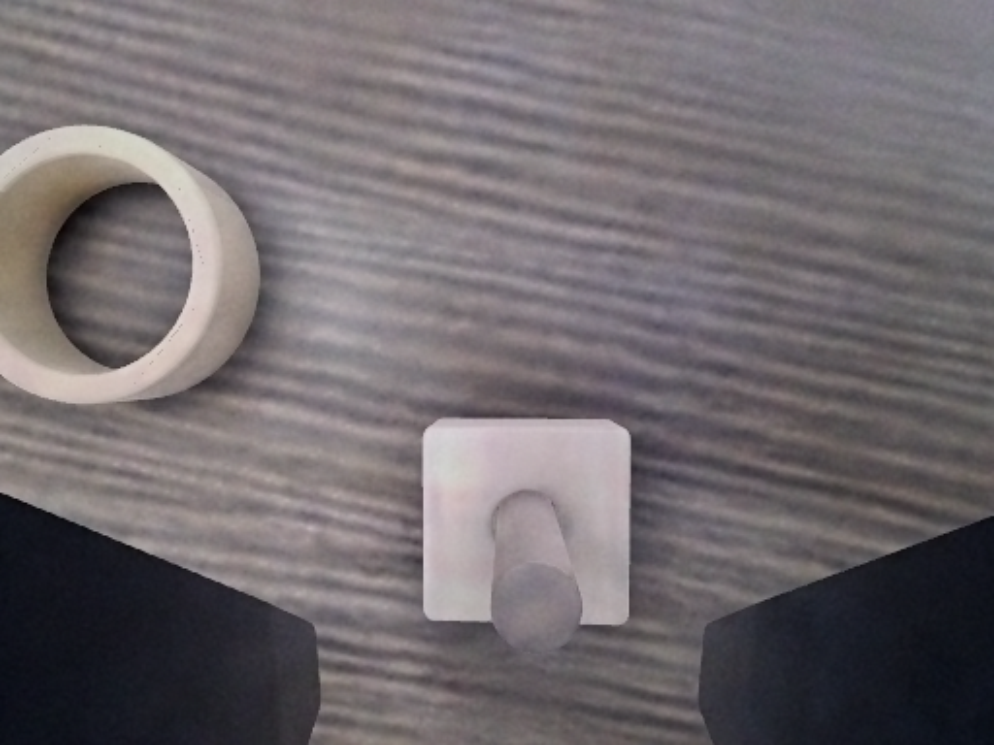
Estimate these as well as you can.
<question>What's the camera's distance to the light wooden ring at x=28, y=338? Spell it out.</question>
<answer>One hundred four millimetres.</answer>
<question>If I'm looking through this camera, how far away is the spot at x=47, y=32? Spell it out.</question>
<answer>One hundred fourteen millimetres.</answer>
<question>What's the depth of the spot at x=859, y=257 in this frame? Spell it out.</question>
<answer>One hundred eleven millimetres.</answer>
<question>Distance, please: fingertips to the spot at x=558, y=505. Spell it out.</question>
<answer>Twenty-three millimetres.</answer>
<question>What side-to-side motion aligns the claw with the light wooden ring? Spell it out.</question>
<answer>Left: seventy-three millimetres.</answer>
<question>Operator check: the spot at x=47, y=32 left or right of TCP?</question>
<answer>Left.</answer>
